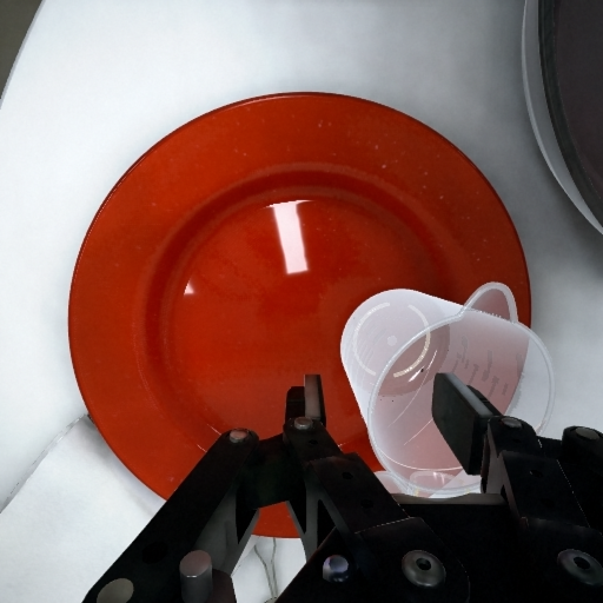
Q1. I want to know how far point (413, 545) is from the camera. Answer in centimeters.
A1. about 6.6 centimeters

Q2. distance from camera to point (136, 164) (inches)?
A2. about 7.5 inches

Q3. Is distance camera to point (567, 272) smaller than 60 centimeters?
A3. yes

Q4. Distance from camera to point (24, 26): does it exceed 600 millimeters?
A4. yes

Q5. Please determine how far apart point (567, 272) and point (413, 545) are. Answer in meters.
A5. about 0.255 meters

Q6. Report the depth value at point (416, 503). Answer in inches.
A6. about 3.5 inches

